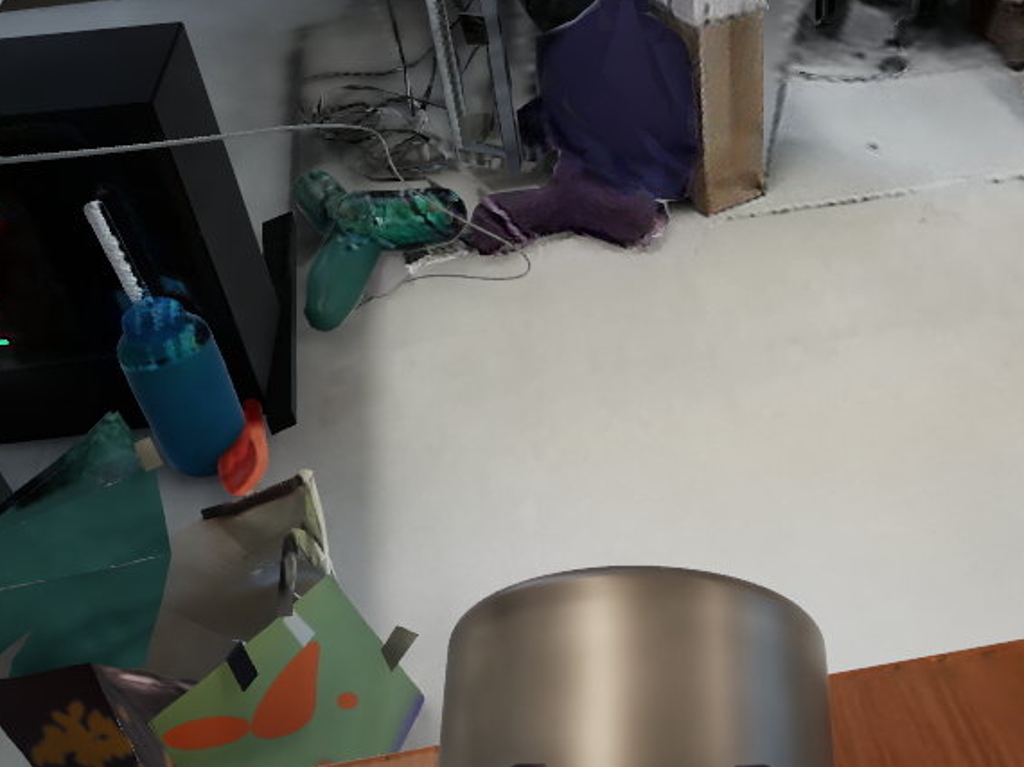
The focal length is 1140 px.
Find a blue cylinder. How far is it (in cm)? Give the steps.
Pixel: (196, 414)
Edge pixels: (116, 354), (199, 318)
Size in pixels = sqrt((199 - 116)^2 + (354 - 318)^2) = 90 px
Real size: about 11.2 cm
Distance = focal length * real size / size in pixels = 1140 * 11.2 / 90 = 141.9 cm
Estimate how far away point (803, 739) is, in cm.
23.3
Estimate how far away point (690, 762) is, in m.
0.215
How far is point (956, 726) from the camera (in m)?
0.385
